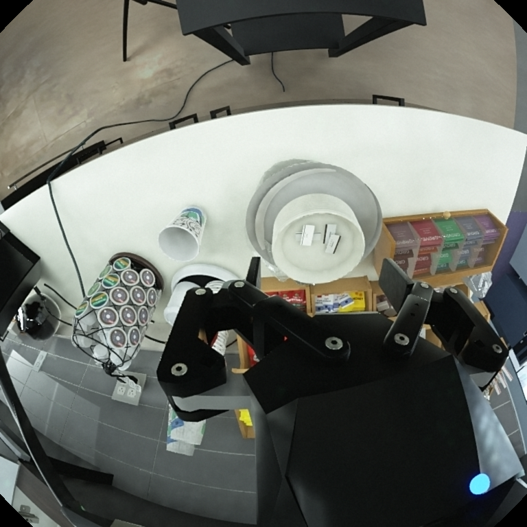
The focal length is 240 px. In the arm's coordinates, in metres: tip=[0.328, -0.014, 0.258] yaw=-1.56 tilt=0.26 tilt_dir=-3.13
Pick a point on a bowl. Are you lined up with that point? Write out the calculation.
Bowl: at (298, 262)
Where the gripper would land: (298, 165)
Gap right in the image ≈ 0.007 m
Gap up in the image ≈ -0.157 m
Image right, in the arm's axes = (cos(yaw), sin(yaw)) = (cos(-1.56), sin(-1.56)) = (0.011, -1.000)
Image up, in the arm's axes = (-sin(yaw), cos(yaw)) = (1.000, 0.011)
Move = gap right · image right + gap up · image up = 0.007 · (0.011, -1.000) + (-0.157) · (1.000, 0.011) = (-0.157, -0.009) m
Target = tip + move = (0.328, -0.014) + (-0.157, -0.009) = (0.171, -0.023) m
Distance to move = √((-0.157)² + (-0.009)²) = 0.157 m
Lined up (within 0.02 m)? 0.157 ≥ 0.02, so no
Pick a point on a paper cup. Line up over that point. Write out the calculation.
Paper cup: at (186, 226)
Where the gripper would land: (298, 165)
Gap right in the image ≈ -0.194 m
Gap up in the image ≈ -0.106 m
Image right, in the arm's axes = (cos(yaw), sin(yaw)) = (cos(-1.56), sin(-1.56)) = (0.011, -1.000)
Image up, in the arm's axes = (-sin(yaw), cos(yaw)) = (1.000, 0.011)
Move = gap right · image right + gap up · image up = -0.194 · (0.011, -1.000) + (-0.106) · (1.000, 0.011) = (-0.108, 0.193) m
Target = tip + move = (0.328, -0.014) + (-0.108, 0.193) = (0.220, 0.179) m
Distance to move = √((-0.108)² + 0.193²) = 0.221 m
Lined up before moving (within 0.02 m)? 0.221 ≥ 0.02, so no
